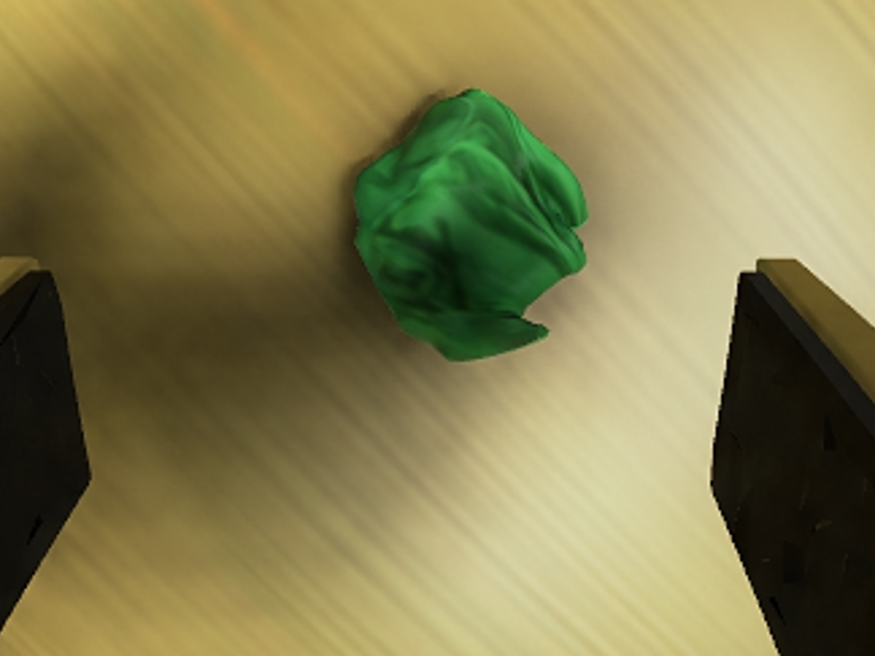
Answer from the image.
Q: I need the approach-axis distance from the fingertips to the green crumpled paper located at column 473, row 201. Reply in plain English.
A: Along the tool axis, the green crumpled paper sits beyond the tool tip by 0.063 m.
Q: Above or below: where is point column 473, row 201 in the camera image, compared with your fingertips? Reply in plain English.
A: In the camera image, point column 473, row 201 is above the fingertips.
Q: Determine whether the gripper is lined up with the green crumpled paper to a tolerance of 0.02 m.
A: yes
